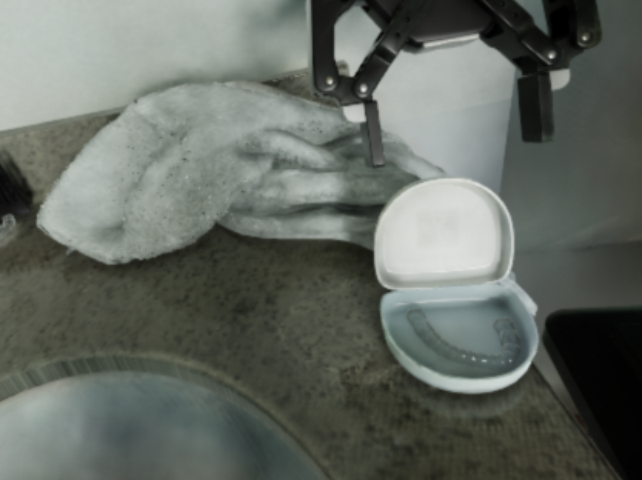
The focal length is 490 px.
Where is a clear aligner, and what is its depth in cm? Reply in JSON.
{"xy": [417, 322], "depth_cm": 28.2}
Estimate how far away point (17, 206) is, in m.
0.478
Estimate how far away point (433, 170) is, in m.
0.418
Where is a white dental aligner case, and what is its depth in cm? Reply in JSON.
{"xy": [442, 250], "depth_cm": 29.9}
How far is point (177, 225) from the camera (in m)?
0.371
